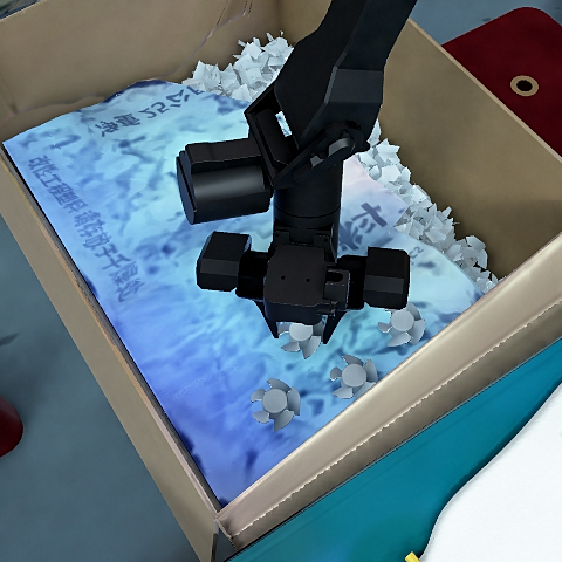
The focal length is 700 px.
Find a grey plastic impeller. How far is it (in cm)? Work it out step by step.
Position in the image: (285, 402)
Opposite edges: (257, 421), (294, 387)
Span in pixels = sqrt((294 - 257)^2 + (421 - 387)^2) = 50 px
True span: about 4.5 cm
Distance from the camera = focal length * true span / span in pixels = 700 * 4.5 / 50 = 63.0 cm
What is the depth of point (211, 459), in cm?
65.1
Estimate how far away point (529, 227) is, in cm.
68.3
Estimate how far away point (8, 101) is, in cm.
75.0
